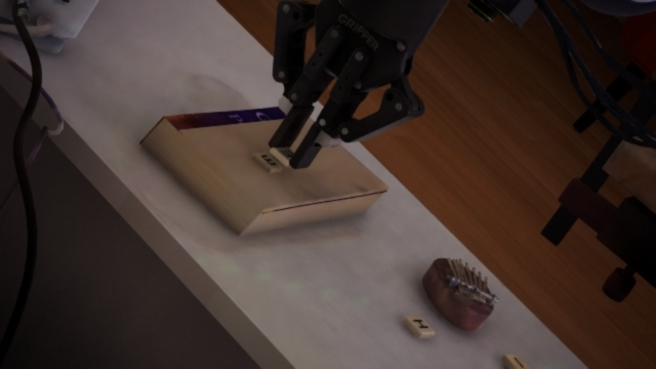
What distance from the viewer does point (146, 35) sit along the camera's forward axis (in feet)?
6.017

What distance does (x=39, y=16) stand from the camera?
1.667 m

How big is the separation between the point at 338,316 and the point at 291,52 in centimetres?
20.3

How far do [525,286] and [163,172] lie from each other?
6.670ft

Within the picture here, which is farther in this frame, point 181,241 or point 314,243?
point 314,243

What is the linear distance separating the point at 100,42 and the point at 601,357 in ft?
6.292

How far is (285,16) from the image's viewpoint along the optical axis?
5.415 feet

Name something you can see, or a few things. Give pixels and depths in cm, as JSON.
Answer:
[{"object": "brown kalimba", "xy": [463, 303], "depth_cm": 169.4}]

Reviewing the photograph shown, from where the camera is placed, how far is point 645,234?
194.7 cm

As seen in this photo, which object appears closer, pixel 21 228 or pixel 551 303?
pixel 21 228

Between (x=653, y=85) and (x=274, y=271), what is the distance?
50.8 centimetres

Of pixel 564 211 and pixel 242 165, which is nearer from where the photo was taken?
pixel 242 165

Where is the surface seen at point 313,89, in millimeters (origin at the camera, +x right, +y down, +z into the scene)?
(-11, -68, 1651)

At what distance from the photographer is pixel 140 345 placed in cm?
158.8

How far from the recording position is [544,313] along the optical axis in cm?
357.3

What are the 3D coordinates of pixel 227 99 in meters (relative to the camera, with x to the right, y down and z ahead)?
(-0.080, -0.067, 1.818)

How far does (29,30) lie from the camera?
5.429ft

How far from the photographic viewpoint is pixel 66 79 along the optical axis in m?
1.677
